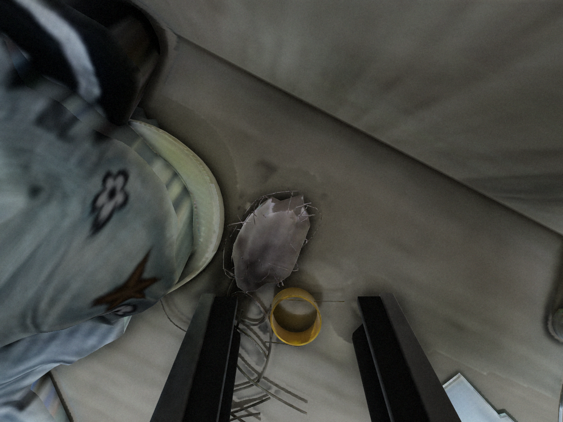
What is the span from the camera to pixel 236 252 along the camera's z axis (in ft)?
0.381

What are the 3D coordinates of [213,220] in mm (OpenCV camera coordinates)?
(-23, 3, 112)

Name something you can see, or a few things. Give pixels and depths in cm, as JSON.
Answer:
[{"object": "cream ring", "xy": [180, 154], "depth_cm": 11.1}, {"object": "tangled thin dark strands", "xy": [238, 321], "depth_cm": 12.3}, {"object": "yellow ring", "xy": [290, 340], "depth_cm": 11.9}]

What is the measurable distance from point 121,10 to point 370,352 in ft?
0.433

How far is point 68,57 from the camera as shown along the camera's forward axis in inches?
3.79

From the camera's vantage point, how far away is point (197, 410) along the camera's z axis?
0.077 m

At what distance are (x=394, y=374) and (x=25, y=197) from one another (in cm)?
11.6

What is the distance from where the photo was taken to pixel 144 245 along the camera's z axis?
99 mm

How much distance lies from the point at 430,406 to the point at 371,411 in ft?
0.076

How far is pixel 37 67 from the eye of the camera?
0.097 metres

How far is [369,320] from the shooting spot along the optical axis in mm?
101

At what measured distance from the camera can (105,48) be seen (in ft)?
0.309

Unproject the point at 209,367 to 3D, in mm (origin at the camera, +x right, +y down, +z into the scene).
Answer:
(-19, 41, 87)

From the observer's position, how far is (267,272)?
0.115m
